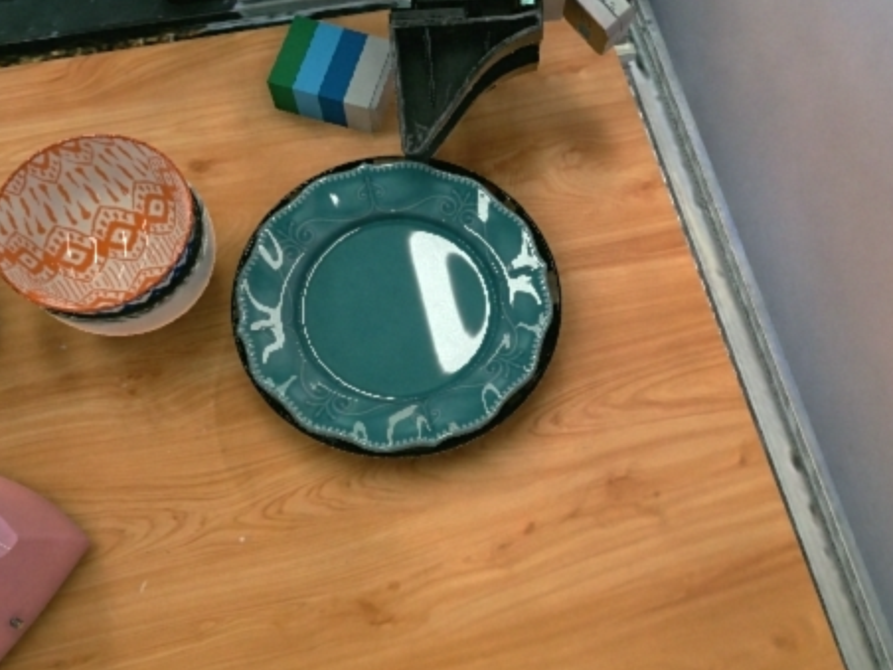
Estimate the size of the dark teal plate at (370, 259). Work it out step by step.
Physical span ≈ 20.4 cm
Edge pixels: (290, 413), (495, 197)
Span in pixels = √((495 - 290)² + (413 - 197)²) = 298 px
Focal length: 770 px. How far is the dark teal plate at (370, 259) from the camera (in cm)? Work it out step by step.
Depth = focal length · physical span / span in pixels = 770 · 20.4 / 298 = 52.7 cm
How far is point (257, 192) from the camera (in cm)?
57.5
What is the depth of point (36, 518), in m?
0.458
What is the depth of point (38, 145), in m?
0.571
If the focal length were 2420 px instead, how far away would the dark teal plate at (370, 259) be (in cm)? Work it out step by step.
Depth = focal length · physical span / span in pixels = 2420 · 20.4 / 298 = 165.7 cm
